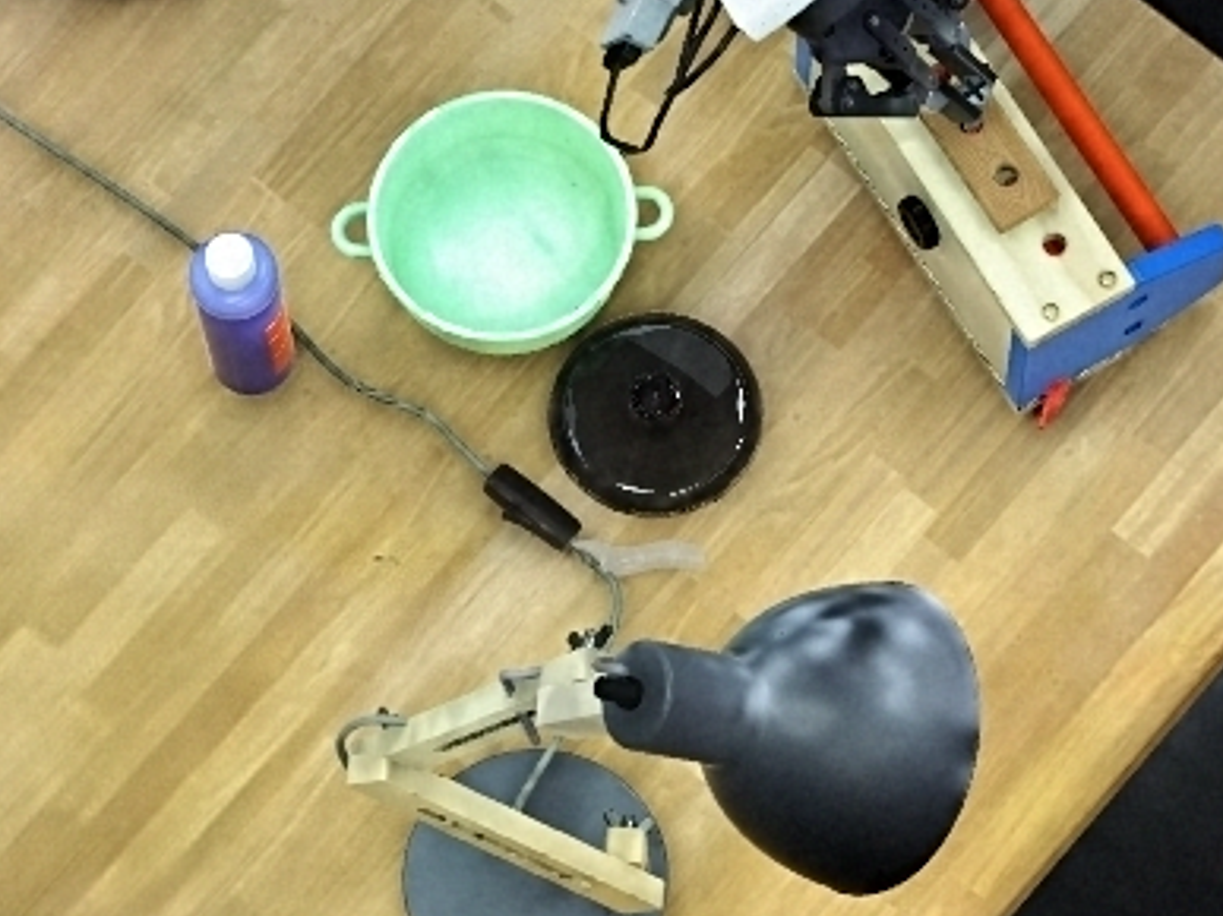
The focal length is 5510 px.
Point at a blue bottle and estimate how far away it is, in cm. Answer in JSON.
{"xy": [235, 352], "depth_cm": 311.6}
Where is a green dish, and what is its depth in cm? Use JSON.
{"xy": [545, 194], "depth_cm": 321.7}
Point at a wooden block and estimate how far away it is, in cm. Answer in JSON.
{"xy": [968, 162], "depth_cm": 307.5}
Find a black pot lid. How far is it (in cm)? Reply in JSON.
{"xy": [643, 446], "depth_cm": 314.9}
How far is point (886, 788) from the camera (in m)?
2.626
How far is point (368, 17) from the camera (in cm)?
326.1
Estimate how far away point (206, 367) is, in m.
3.194
